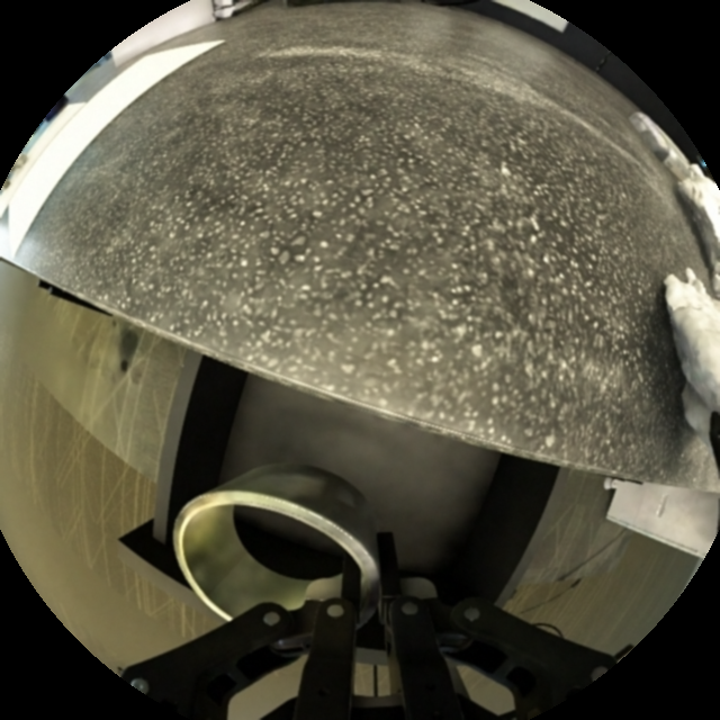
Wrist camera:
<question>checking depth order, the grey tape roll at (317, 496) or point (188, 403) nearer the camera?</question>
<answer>grey tape roll at (317, 496)</answer>
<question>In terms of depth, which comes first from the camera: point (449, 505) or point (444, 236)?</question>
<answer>point (444, 236)</answer>
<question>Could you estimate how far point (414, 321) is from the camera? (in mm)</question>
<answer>80</answer>
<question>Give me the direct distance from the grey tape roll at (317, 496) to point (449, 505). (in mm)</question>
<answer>182</answer>
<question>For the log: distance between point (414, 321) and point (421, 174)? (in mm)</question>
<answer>60</answer>
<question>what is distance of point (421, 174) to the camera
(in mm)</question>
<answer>87</answer>
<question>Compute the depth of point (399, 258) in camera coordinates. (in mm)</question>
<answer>82</answer>
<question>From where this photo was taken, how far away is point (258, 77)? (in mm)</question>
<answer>97</answer>
